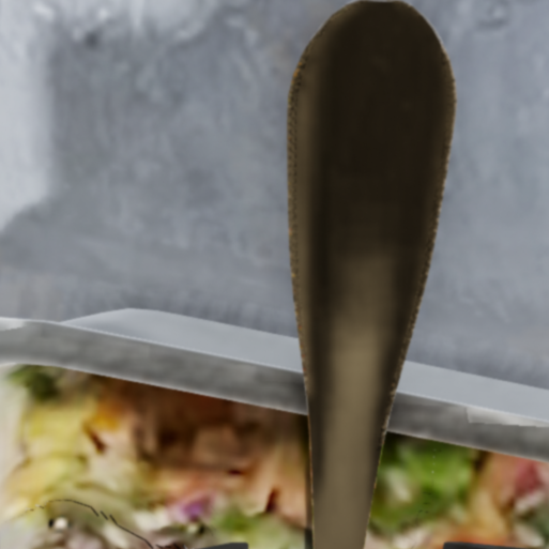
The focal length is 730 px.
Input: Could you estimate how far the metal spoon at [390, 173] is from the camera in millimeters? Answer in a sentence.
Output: Its depth is about 80 mm.
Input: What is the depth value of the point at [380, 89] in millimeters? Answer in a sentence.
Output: That's 75 mm.
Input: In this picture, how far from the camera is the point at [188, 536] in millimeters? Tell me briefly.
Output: 145 mm, roughly.
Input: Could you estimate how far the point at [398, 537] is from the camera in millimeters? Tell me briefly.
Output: Somewhere near 141 mm.
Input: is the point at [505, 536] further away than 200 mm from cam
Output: no
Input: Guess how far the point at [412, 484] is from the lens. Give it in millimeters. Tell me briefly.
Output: Approximately 141 mm.
